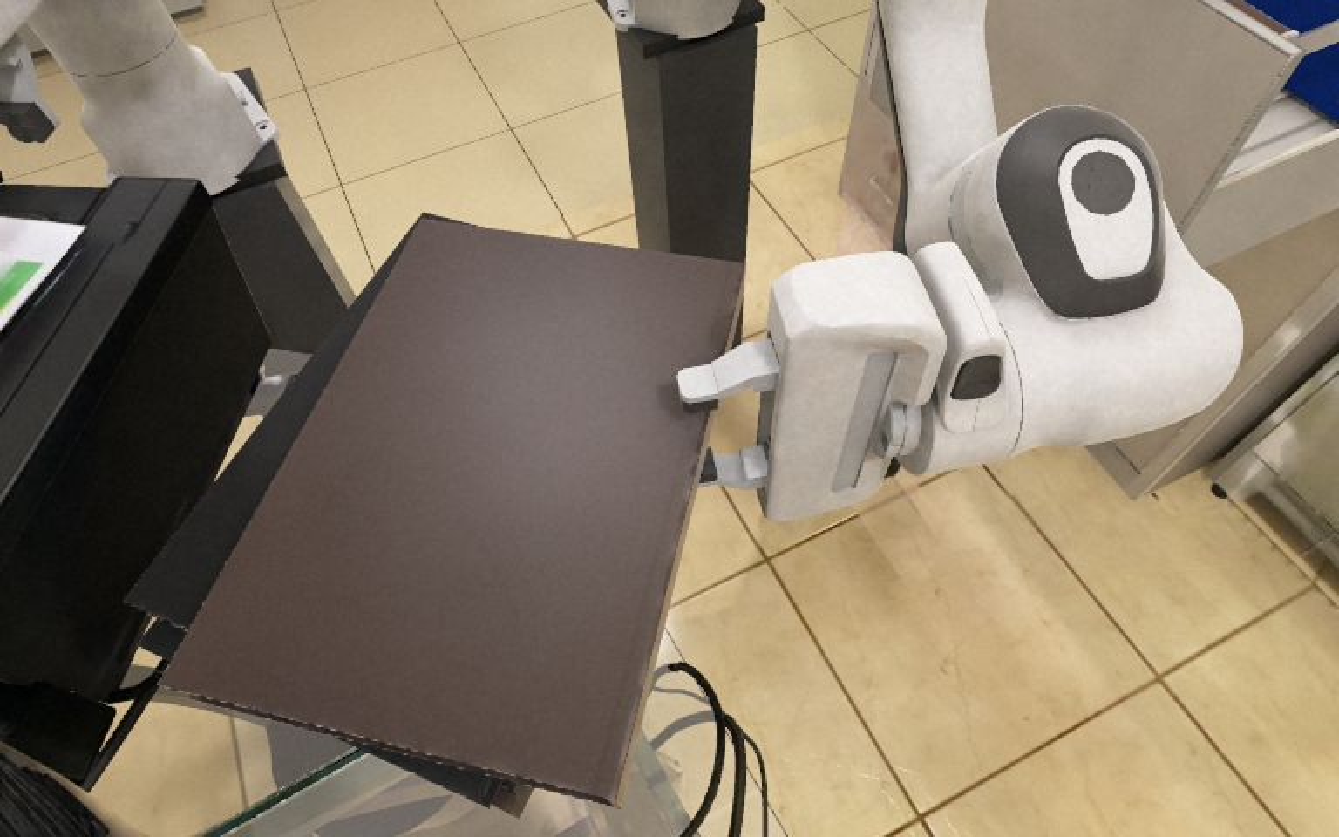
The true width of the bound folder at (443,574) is 21.6 cm.
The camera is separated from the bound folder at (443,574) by 37.6 cm.
